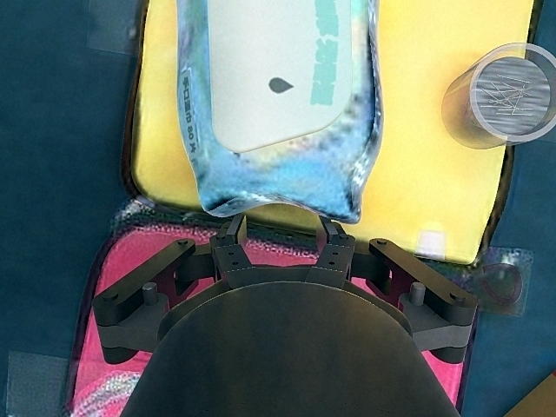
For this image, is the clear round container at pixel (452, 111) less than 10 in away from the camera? Yes
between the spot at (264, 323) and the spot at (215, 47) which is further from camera The spot at (215, 47)
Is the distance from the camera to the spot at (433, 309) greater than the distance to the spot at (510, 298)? No
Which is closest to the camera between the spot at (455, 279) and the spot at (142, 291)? The spot at (142, 291)
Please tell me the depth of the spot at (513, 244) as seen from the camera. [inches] About 8.8 in
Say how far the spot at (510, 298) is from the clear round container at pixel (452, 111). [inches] About 5.8 in
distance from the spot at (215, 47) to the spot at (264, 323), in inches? About 5.5 in
